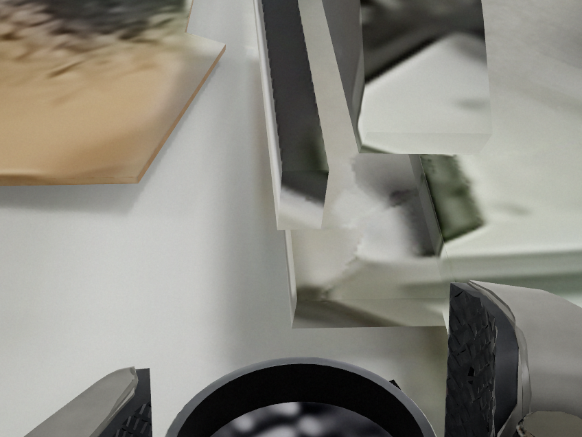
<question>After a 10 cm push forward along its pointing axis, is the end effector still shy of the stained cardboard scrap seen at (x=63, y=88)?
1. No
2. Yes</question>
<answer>2</answer>
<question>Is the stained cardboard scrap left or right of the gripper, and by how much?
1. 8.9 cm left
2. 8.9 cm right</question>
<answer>1</answer>
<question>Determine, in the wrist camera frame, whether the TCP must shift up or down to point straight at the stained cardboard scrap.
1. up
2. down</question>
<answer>1</answer>
